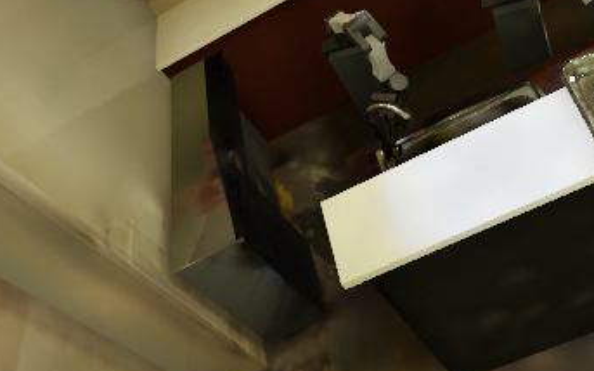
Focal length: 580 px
<question>From this vantage point, how far off is point [58, 85]?
Options: 6.2m | 3.6m | 2.1m</question>
<answer>2.1m</answer>
<question>Distance of point [440, 188] from the lens?
Options: 1.6m | 3.0m</question>
<answer>1.6m</answer>
<question>Could you tell me how far apart point [335, 286] and point [309, 35] really are?
Options: 0.7m | 2.4m | 1.3m | 4.2m</question>
<answer>1.3m</answer>
<question>So how far away from us is point [309, 35] in this picture?
Options: 1.8m | 3.1m</question>
<answer>3.1m</answer>
<question>If I'm looking through this camera, how far away is point [335, 286]?
Options: 2.8m | 1.8m</question>
<answer>2.8m</answer>
<question>Now determine: point [148, 333] or point [28, 153], which is farther from the camera?
Options: point [28, 153] | point [148, 333]</question>
<answer>point [148, 333]</answer>
<question>Point [449, 0] is how far from the camera?
Options: 3.1m | 1.9m</question>
<answer>3.1m</answer>
<question>Now find how far point [440, 188] is from point [449, 0].
Options: 8.2m | 3.9m | 1.8m</question>
<answer>1.8m</answer>
